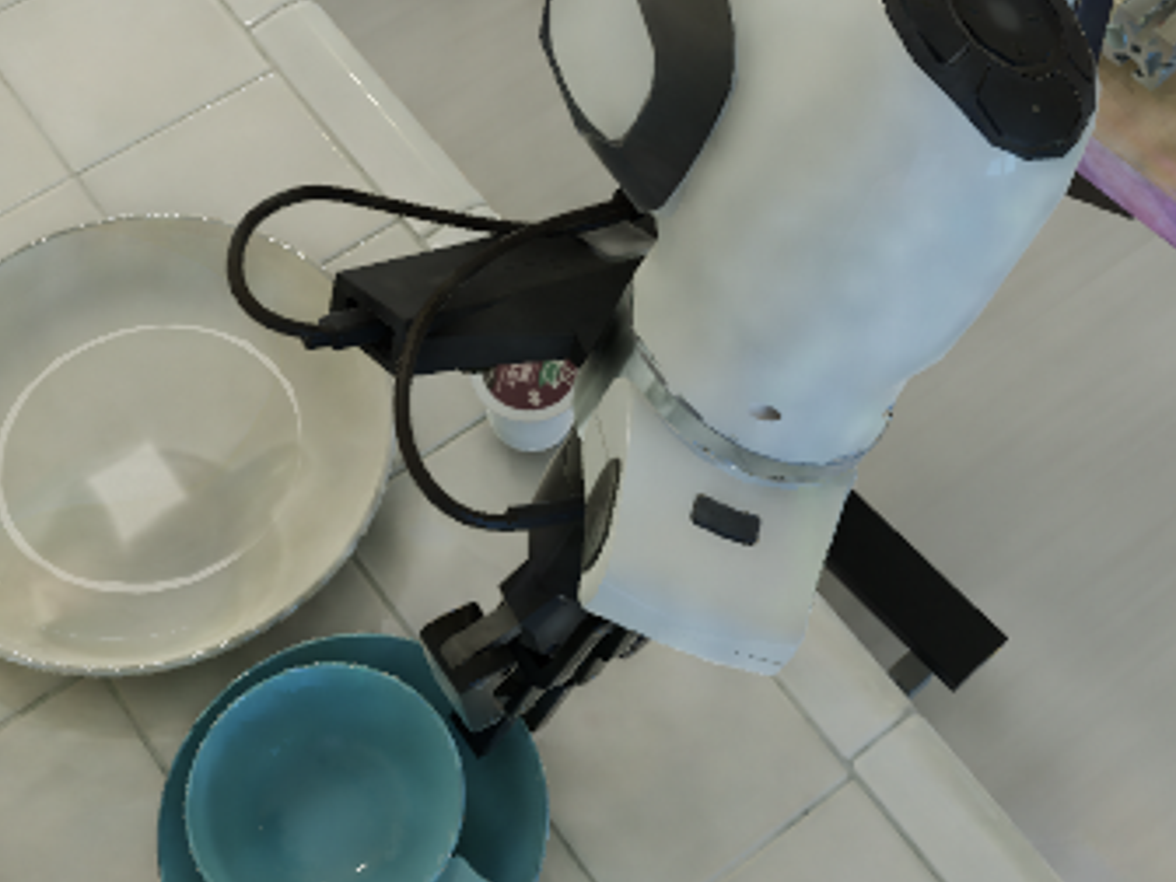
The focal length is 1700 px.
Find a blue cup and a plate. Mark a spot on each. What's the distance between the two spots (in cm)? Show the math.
Blue cup: pixel (306, 841), depth ≈ 66.4 cm
Plate: pixel (138, 509), depth ≈ 73.1 cm
Offset in the image plane ≈ 15.2 cm
Depth offset = 73.1 - 66.4 = 6.7 cm
Distance = √(offset in the image plane² + depth offset²) = √(15.2² + 6.7²) = 16.6 cm
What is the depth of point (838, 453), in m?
0.489
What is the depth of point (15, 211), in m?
0.806
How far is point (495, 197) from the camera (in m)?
1.920
